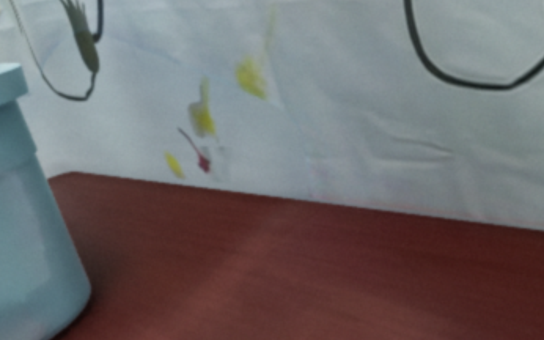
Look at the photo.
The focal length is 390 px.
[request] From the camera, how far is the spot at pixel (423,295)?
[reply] 30.8 cm
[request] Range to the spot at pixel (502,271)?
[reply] 30.0 cm
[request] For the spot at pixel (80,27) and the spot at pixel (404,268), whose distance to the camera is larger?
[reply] The spot at pixel (80,27)
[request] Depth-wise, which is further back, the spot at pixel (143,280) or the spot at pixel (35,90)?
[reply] The spot at pixel (35,90)
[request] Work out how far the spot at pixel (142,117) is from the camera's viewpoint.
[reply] 58.1 cm
